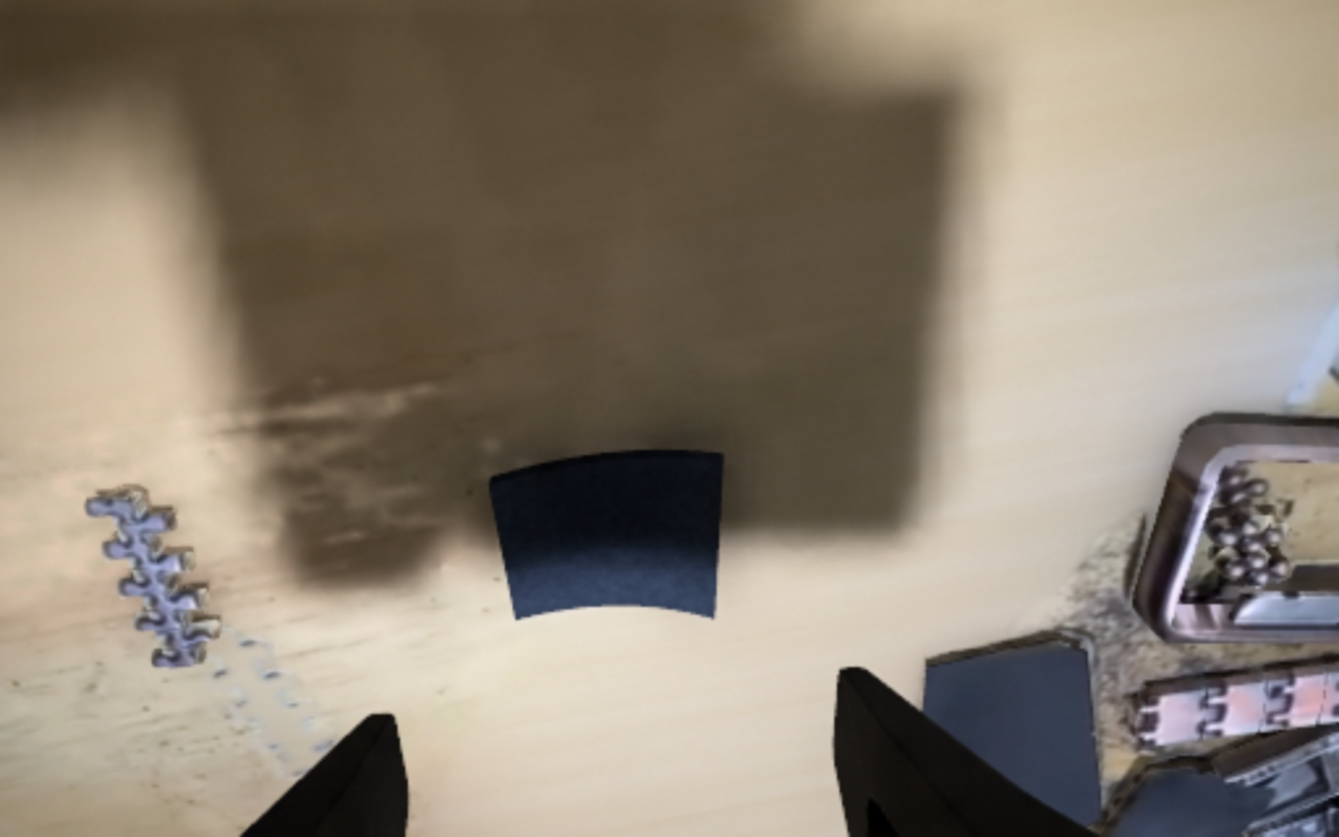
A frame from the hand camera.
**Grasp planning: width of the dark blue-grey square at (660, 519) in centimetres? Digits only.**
4

